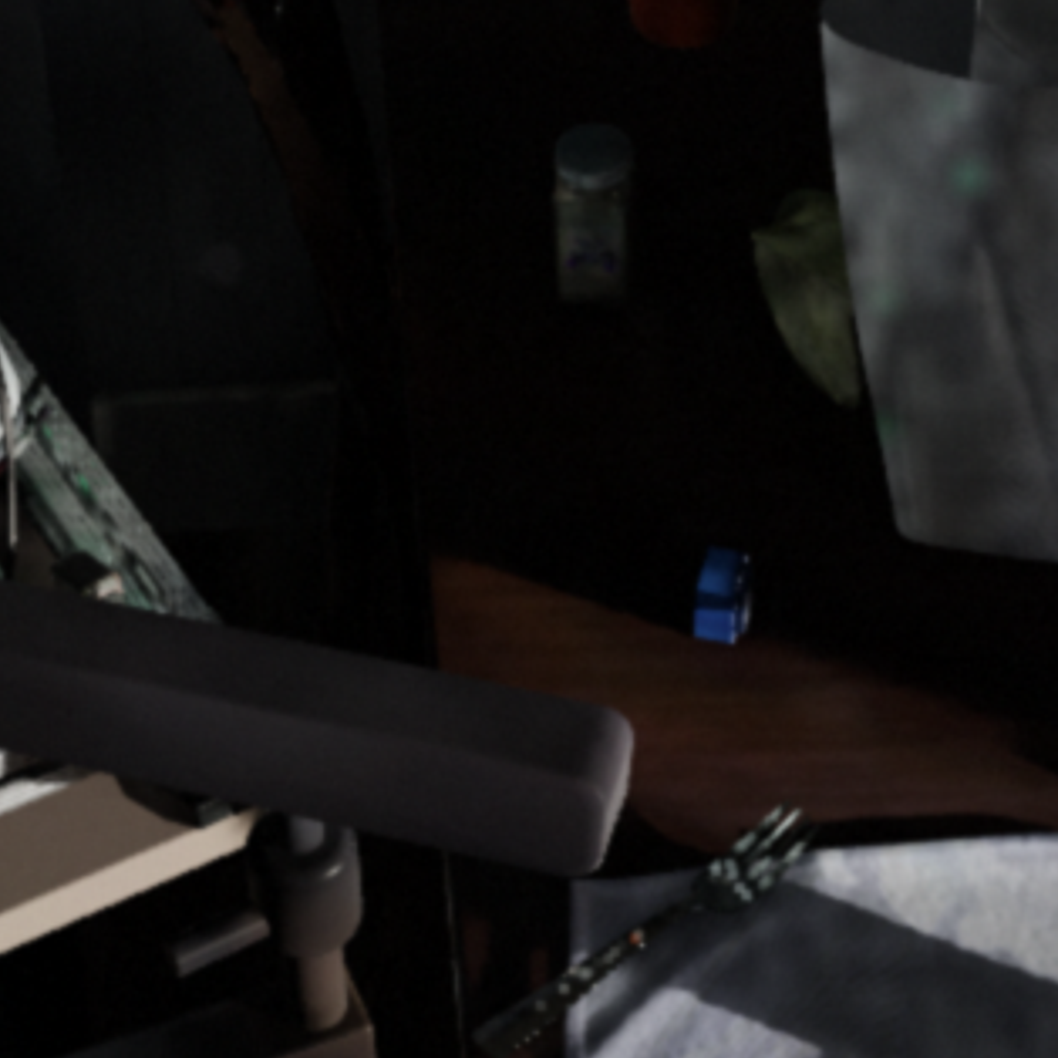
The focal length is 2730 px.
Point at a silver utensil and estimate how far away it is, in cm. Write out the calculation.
Position in the image: (712, 887)
Edge pixels: (490, 1057), (801, 829)
Apparent size = √((801 − 490)² + (1057 − 829)²) = 386 px
Physical size ≈ 17.8 cm
Depth = focal length × physical size ÷ apparent size = 2730 × 17.8 ÷ 386 = 125.9 cm
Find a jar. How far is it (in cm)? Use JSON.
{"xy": [611, 254], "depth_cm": 152.3}
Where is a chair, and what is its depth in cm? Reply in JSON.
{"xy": [271, 38], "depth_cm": 171.5}
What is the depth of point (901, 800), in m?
1.26
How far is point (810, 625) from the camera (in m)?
1.35
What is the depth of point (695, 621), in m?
1.34
